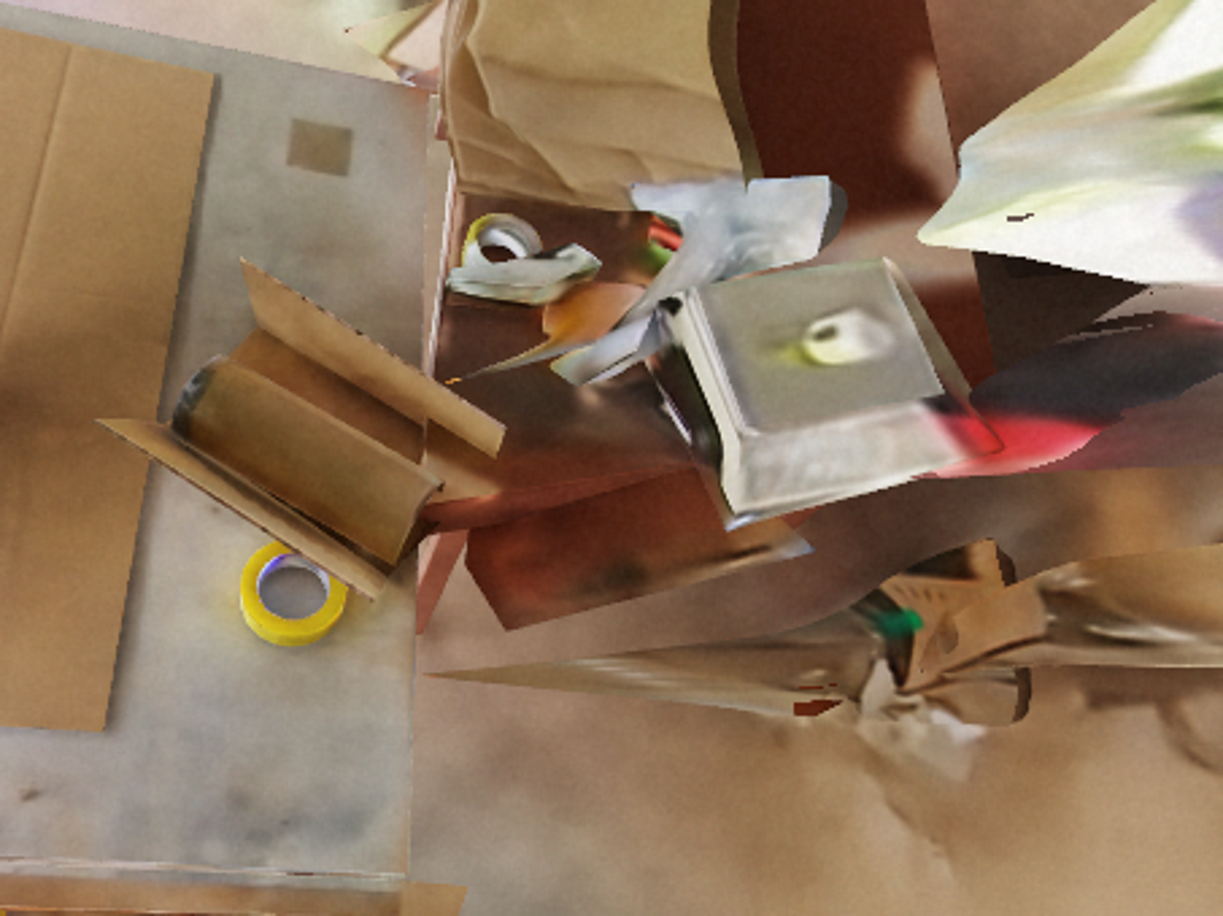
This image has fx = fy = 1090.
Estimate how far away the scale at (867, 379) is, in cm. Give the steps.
Actual size ≈ 32.0 cm
Edge pixels: (788, 270), (851, 496)
Apparent size = √((851 - 788)² + (496 - 270)²) = 235 px
Distance = focal length · actual size / apparent size = 1090 · 32.0 / 235 = 148.4 cm
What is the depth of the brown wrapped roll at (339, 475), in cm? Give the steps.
Actual size ≈ 33.4 cm
Edge pixels: (186, 385), (423, 525)
Apparent size = √((423 - 186)² + (525 - 385)²) = 275 px
Distance = focal length · actual size / apparent size = 1090 · 33.4 / 275 = 132.4 cm
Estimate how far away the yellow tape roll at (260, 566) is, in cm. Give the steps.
Actual size ≈ 12.4 cm
Edge pixels: (243, 572), (331, 629)
Apparent size = √((331 - 243)² + (629 - 572)²) = 105 px
Distance = focal length · actual size / apparent size = 1090 · 12.4 / 105 = 128.7 cm
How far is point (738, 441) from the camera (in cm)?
138.5
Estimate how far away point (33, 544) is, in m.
1.283
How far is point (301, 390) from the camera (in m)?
1.446
